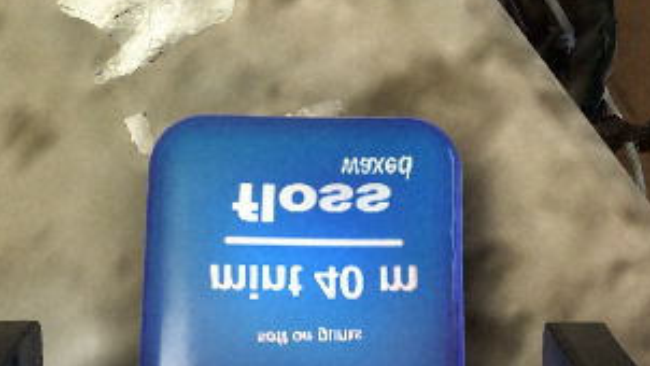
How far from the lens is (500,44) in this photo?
7.30 inches

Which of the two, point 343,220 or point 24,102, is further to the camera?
point 24,102

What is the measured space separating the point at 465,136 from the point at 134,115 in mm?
47

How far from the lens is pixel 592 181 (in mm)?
180

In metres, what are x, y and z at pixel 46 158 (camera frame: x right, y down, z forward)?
(-0.039, -0.003, 0.182)

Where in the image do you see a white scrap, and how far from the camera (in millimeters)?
[177,18], 185 millimeters

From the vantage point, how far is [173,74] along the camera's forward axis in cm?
18.5

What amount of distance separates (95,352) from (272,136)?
0.038 m

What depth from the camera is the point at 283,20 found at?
18.7cm

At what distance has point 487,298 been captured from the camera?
0.176 meters

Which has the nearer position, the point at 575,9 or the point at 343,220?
the point at 343,220

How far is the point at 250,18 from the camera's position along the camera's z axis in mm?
187

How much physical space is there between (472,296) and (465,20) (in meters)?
0.040

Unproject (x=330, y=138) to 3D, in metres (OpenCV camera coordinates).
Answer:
(0.001, -0.006, 0.164)

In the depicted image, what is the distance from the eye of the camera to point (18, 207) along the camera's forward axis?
0.590 feet

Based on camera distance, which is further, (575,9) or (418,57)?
(575,9)

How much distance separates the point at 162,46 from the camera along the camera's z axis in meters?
0.184

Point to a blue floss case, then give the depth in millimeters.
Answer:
[332,298], 158 millimeters
